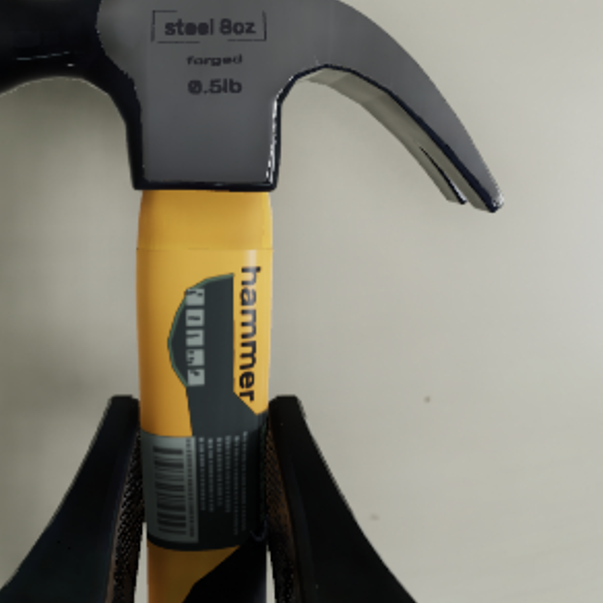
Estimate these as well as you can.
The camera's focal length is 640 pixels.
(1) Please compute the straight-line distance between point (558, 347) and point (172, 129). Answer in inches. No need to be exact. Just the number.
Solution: 5
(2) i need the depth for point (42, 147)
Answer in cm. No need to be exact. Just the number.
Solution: 14
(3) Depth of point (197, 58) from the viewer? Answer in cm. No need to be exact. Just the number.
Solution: 10
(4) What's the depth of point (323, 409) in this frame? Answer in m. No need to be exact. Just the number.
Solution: 0.17
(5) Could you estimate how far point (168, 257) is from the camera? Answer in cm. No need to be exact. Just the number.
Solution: 11
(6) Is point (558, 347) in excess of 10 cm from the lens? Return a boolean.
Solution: true
